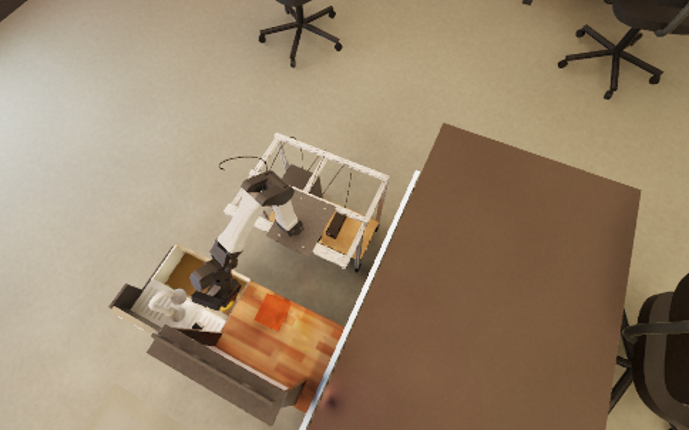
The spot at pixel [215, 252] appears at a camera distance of 38 inches.
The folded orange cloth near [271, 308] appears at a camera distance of 47 inches.
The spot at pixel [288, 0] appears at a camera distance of 81 inches.
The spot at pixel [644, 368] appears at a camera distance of 48 inches.
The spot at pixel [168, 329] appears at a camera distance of 32 inches.
